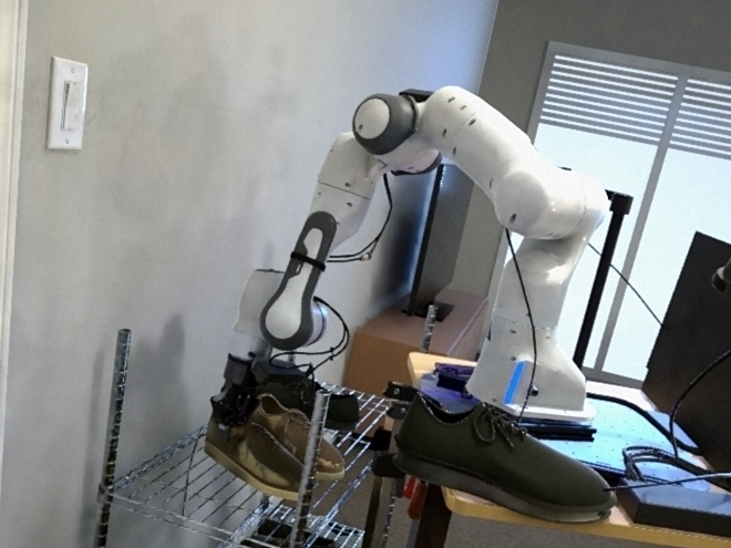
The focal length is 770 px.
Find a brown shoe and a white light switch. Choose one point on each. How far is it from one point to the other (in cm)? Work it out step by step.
Brown shoe: at (250, 451), depth ≈ 150.4 cm
White light switch: at (55, 107), depth ≈ 106.1 cm
Offset in the image plane ≈ 55.9 cm
Depth offset = 150.4 - 106.1 = 44.3 cm
Total distance = √(offset in the image plane² + depth offset²) = √(55.9² + 44.3²) = 71.3 cm
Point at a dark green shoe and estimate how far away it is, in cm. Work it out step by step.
Pixel: (423, 444)
Edges: (402, 423), (616, 497)
Apparent size = √((616 - 402)² + (497 - 423)²) = 226 px
Physical size ≈ 30.5 cm
Distance from the camera = focal length × physical size / apparent size = 770 × 30.5 / 226 = 103.9 cm
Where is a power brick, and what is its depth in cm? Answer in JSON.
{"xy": [669, 502], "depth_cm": 105.4}
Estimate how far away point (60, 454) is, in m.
1.31
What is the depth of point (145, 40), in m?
1.25
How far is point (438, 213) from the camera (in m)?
3.20
